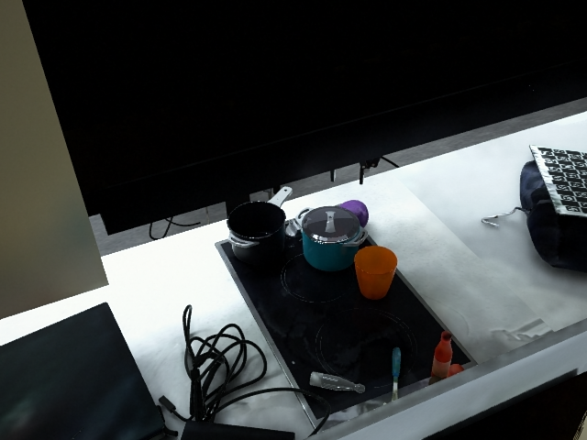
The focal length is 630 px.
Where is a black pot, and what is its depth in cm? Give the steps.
Position in the image: (267, 221)
Edges: (227, 219), (285, 227)
Size in pixels = sqrt((285 - 227)**2 + (227 - 219)**2) = 59 px
Actual size ~ 11.8 cm
Distance from the camera = focal length * actual size / size in pixels = 630 * 11.8 / 59 = 126.0 cm
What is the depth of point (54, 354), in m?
0.986
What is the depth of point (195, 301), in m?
1.189
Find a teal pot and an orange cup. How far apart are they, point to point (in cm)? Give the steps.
Teal pot: pixel (321, 253), depth ~ 119.3 cm
Orange cup: pixel (373, 272), depth ~ 119.9 cm
Difference across the image ~ 10.7 cm
Depth difference = 119.9 - 119.3 = 0.6 cm
Distance = sqrt(difference across the image**2 + depth difference**2) = sqrt(10.7**2 + 0.6**2) = 10.7 cm
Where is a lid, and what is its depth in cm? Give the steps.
Position in the image: (331, 228)
Edges: (301, 225), (359, 225)
Size in pixels = 359 - 301 = 58 px
Actual size ~ 11.0 cm
Distance from the camera = focal length * actual size / size in pixels = 630 * 11.0 / 58 = 119.5 cm
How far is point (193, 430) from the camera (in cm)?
94.9
